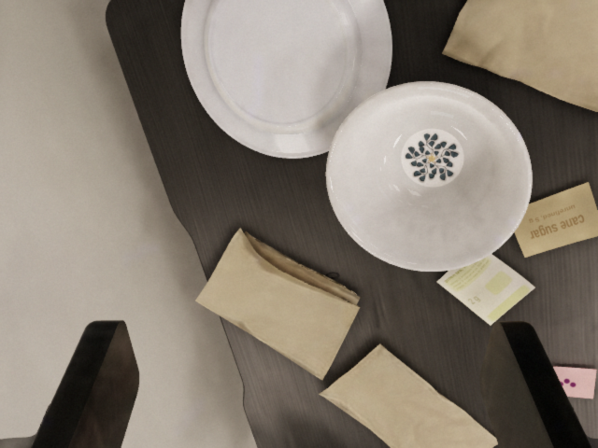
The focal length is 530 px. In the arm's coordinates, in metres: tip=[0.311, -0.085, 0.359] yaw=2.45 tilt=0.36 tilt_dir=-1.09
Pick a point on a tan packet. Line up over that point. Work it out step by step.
Tan packet: at (551, 226)
Spot straight below the gripper: (435, 86)
Offset right in the picture ≈ 0.098 m
Offset up in the picture ≈ -0.116 m
Picture right, in the arm's axes = (cos(yaw), sin(yaw)) = (cos(2.45), sin(2.45)) = (-0.770, 0.638)
Picture up, in the arm's axes = (-sin(yaw), cos(yaw)) = (-0.638, -0.770)
Move = offset right × picture right + offset up × picture up = 0.098 × (-0.770, 0.638) + (-0.116) × (-0.638, -0.770) = (-0.001, 0.152) m
New position = tip + move = (0.311, -0.085) + (-0.001, 0.152) = (0.310, 0.067) m
Length of the move = √((-0.001)² + 0.152²) = 0.152 m
Lined up to begin with (within 0.02 m)? 0.152 ≥ 0.02, so no
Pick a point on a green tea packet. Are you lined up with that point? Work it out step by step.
Green tea packet: at (491, 301)
Spot straight below the gripper: (435, 86)
Offset right in the picture ≈ 0.064 m
Offset up in the picture ≈ -0.196 m
Picture right, in the arm's axes = (cos(yaw), sin(yaw)) = (cos(2.45), sin(2.45)) = (-0.770, 0.638)
Picture up, in the arm's axes = (-sin(yaw), cos(yaw)) = (-0.638, -0.770)
Move = offset right × picture right + offset up × picture up = 0.064 × (-0.770, 0.638) + (-0.196) × (-0.638, -0.770) = (0.076, 0.192) m
New position = tip + move = (0.311, -0.085) + (0.076, 0.192) = (0.387, 0.107) m
Length of the move = √(0.076² + 0.192²) = 0.206 m
Lined up (within 0.02 m)? 0.206 ≥ 0.02, so no
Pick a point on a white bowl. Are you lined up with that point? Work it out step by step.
White bowl: at (402, 192)
Spot straight below the gripper: (435, 86)
Offset right in the picture ≈ -0.022 m
Offset up in the picture ≈ -0.102 m
Picture right, in the arm's axes = (cos(yaw), sin(yaw)) = (cos(2.45), sin(2.45)) = (-0.770, 0.638)
Picture up, in the arm's axes = (-sin(yaw), cos(yaw)) = (-0.638, -0.770)
Move = offset right × picture right + offset up × picture up = -0.022 × (-0.770, 0.638) + (-0.102) × (-0.638, -0.770) = (0.082, 0.065) m
New position = tip + move = (0.311, -0.085) + (0.082, 0.065) = (0.393, -0.020) m
Length of the move = √(0.082² + 0.065²) = 0.105 m
Lined up (within 0.02 m)? 0.105 ≥ 0.02, so no
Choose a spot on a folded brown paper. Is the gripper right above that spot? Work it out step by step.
Folded brown paper: at (316, 328)
Spot straight below the gripper: (435, 86)
Offset right in the picture ≈ -0.096 m
Offset up in the picture ≈ -0.262 m
Picture right, in the arm's axes = (cos(yaw), sin(yaw)) = (cos(2.45), sin(2.45)) = (-0.770, 0.638)
Picture up, in the arm's axes = (-sin(yaw), cos(yaw)) = (-0.638, -0.770)
Move = offset right × picture right + offset up × picture up = -0.096 × (-0.770, 0.638) + (-0.262) × (-0.638, -0.770) = (0.241, 0.140) m
New position = tip + move = (0.311, -0.085) + (0.241, 0.140) = (0.552, 0.055) m
Length of the move = √(0.241² + 0.140²) = 0.279 m
Lined up (within 0.02 m)? 0.279 ≥ 0.02, so no
